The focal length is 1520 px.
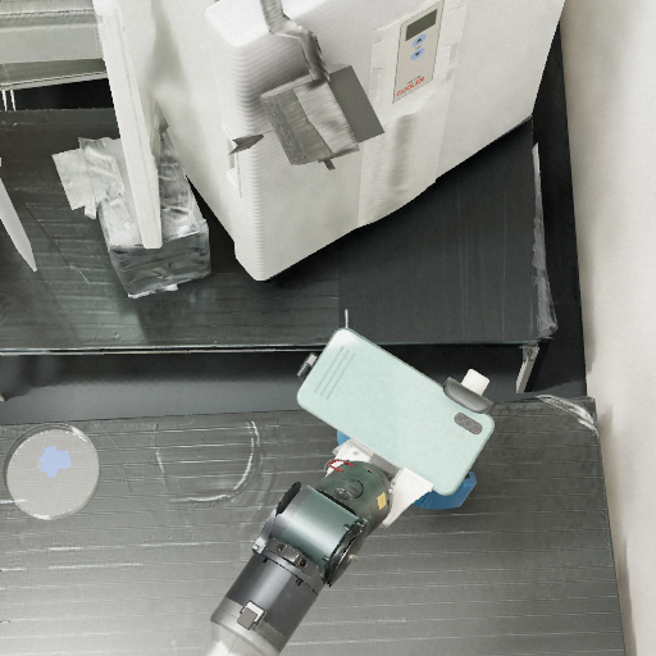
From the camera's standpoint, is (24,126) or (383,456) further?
(24,126)

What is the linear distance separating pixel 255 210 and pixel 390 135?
13.6 centimetres

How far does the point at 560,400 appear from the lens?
1460 millimetres

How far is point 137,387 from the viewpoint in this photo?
163.3 cm

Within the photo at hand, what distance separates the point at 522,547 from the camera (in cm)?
140.8

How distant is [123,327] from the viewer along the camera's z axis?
1.49 meters

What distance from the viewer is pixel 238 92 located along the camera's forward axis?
1.13 meters

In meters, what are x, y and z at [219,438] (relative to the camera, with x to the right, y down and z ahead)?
(-0.103, 0.106, 1.449)

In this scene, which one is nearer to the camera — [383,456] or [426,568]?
[383,456]

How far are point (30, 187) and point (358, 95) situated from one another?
1.753 ft

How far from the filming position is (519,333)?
148.7 centimetres

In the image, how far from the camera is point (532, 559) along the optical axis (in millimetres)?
1404

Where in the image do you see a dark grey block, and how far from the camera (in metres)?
[308,142], 1.108 metres

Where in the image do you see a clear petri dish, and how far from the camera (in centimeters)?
(58, 459), 144.0 centimeters

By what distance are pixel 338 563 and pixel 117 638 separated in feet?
1.18

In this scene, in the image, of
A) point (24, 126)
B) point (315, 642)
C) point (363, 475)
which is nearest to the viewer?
point (363, 475)

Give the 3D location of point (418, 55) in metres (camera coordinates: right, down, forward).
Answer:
(0.074, -0.222, 1.242)

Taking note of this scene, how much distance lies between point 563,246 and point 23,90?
2.124 feet

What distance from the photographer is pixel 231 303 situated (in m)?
1.50
